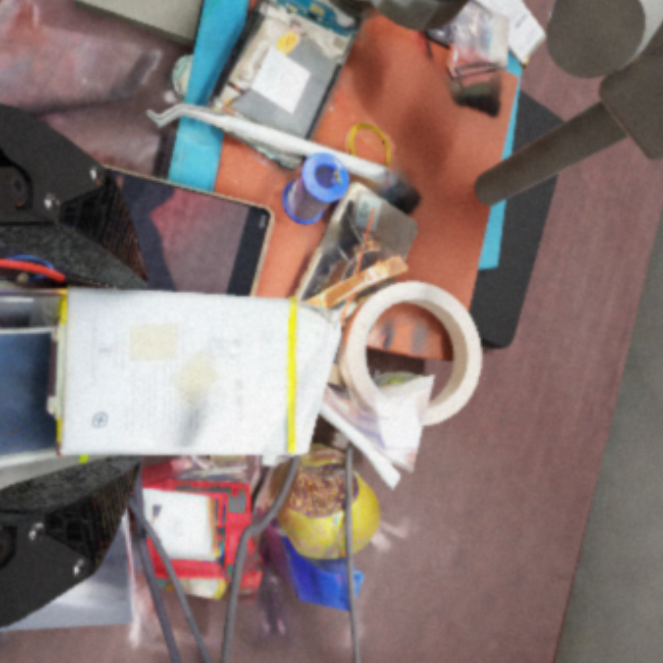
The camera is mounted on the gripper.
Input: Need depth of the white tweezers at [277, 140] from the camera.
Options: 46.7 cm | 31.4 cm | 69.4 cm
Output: 31.4 cm
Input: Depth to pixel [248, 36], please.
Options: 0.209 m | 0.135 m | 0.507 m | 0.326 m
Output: 0.326 m
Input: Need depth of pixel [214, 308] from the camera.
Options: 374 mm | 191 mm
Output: 191 mm
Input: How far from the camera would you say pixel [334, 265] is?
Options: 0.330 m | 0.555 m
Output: 0.330 m
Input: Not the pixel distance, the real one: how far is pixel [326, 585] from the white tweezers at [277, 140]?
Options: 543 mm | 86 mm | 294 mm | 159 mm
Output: 294 mm
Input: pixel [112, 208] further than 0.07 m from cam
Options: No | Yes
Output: Yes
